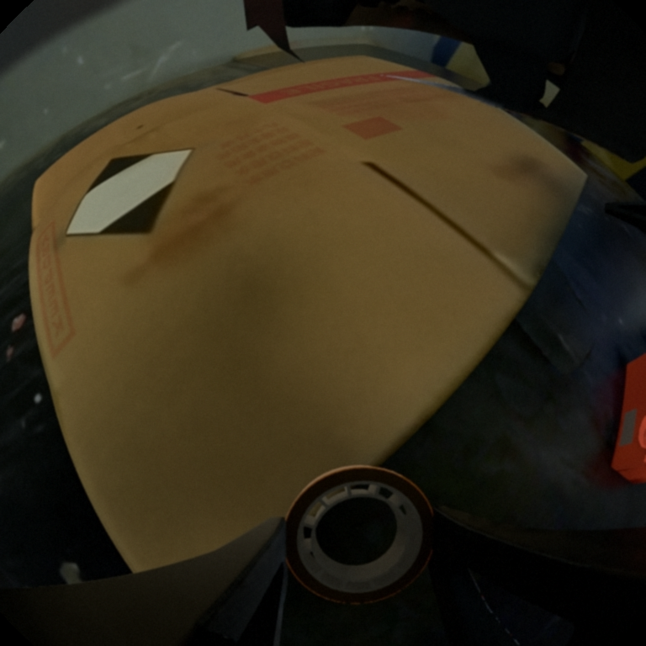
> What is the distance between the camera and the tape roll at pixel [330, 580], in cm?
6.2
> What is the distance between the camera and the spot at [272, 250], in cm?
16.6
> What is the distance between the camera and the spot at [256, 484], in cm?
12.0
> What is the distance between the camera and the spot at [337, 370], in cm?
14.0
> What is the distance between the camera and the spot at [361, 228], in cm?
17.3
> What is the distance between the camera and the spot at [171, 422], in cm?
13.1
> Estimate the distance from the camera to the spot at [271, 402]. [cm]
13.5
